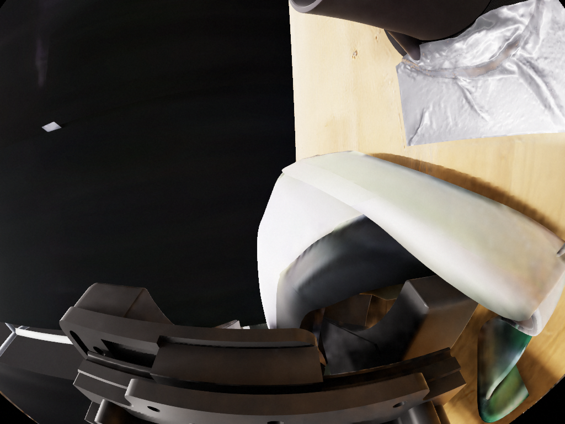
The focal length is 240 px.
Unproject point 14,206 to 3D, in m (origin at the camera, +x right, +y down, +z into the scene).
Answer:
(-0.741, -0.014, 0.362)

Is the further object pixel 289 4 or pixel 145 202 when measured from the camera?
pixel 145 202

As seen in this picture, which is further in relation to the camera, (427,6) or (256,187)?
(256,187)

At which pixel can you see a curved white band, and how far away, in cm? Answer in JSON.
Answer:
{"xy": [318, 250], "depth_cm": 9.8}

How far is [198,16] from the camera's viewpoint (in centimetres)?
40.9

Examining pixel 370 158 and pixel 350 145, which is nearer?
pixel 370 158

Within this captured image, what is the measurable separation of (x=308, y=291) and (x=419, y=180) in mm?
65

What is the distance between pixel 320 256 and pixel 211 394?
74 millimetres

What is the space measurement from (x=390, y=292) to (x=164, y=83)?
1.968 ft

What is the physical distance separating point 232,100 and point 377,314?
1.508ft

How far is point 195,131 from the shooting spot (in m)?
0.466

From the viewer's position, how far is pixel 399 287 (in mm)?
95

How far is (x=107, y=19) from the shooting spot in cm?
33.4

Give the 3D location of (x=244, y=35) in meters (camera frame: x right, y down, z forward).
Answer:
(-0.090, -0.420, 0.459)

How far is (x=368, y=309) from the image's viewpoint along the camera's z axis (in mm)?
168

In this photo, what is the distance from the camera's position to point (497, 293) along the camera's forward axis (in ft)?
0.078

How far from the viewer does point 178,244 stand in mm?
555

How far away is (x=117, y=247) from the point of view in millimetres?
498
